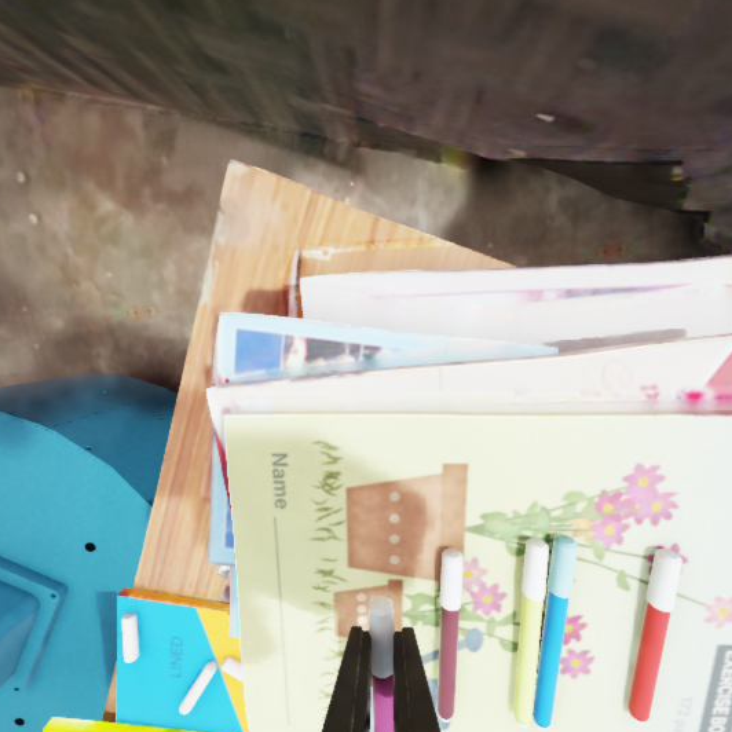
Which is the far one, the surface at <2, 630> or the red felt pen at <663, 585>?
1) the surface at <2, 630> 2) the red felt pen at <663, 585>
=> 1
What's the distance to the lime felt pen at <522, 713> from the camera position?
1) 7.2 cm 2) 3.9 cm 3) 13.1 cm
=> 3
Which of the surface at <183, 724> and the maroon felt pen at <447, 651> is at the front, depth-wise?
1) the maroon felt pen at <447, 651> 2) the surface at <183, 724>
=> 1
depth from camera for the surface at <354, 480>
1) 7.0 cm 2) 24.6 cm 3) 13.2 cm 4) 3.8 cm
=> 3
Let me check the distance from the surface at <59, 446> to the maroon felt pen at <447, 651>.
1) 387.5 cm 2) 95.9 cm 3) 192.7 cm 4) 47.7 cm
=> 4
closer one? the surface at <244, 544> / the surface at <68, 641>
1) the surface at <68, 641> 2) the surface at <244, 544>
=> 2
